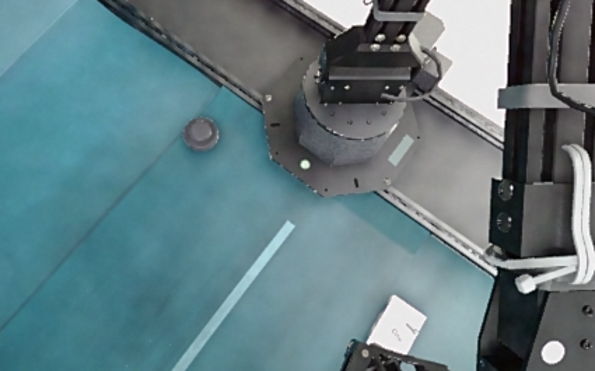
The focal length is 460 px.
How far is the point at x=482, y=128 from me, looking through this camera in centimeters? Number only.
65.3

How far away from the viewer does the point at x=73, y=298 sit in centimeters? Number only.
53.2

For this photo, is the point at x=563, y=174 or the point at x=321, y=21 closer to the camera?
point at x=563, y=174

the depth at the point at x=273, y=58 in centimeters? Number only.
67.1

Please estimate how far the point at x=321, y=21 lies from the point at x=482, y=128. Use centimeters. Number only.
27.3

